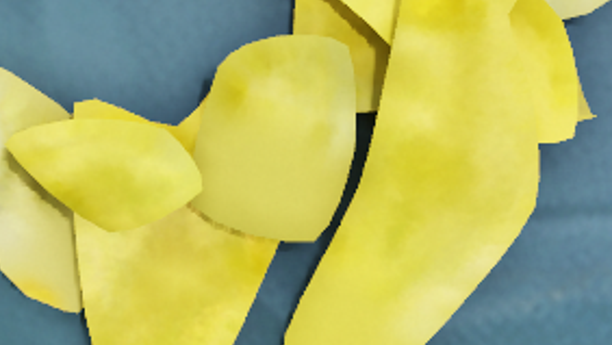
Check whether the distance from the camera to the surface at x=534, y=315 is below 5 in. no
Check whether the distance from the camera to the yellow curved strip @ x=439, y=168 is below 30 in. yes
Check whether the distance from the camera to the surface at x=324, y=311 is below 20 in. yes
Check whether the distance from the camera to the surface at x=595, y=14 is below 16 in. yes
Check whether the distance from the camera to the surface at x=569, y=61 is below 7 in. no
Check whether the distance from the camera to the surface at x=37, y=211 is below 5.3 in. no
